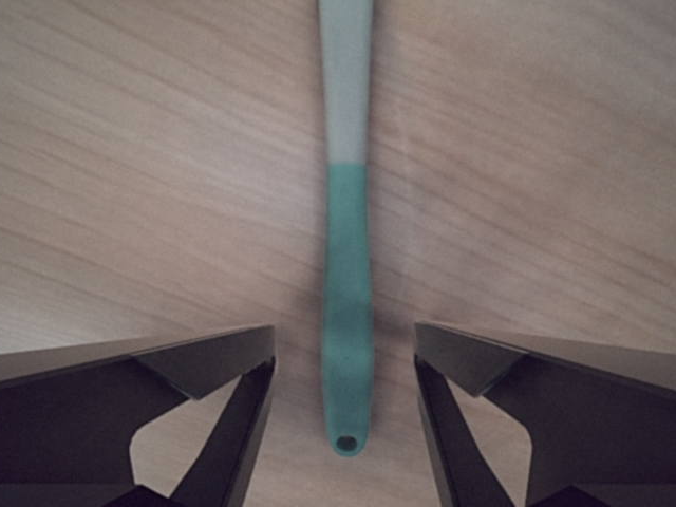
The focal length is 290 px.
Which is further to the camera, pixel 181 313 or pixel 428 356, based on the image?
pixel 181 313

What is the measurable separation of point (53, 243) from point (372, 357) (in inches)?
4.04

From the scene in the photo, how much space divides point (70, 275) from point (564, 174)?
0.493ft

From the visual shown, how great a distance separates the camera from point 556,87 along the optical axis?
71mm

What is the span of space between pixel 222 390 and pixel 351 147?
9.6 cm

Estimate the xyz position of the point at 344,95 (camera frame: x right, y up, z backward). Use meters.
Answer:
(0.002, 0.037, -0.069)

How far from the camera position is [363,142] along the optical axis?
0.073 meters

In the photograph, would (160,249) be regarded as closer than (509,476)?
Yes

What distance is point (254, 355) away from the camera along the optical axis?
0.219ft

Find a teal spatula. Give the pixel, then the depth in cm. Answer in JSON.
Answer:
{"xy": [343, 73], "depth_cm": 6.8}

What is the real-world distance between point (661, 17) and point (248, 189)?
0.110 m

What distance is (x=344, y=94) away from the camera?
6.9 cm

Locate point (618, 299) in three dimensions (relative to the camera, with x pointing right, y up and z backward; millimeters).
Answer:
(91, -15, -89)

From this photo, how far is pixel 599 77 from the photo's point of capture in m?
0.070

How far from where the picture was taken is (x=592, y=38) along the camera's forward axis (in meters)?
0.067

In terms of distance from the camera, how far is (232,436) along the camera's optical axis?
68mm

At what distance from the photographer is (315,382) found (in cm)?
10.7

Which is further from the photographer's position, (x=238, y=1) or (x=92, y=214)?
(x=92, y=214)
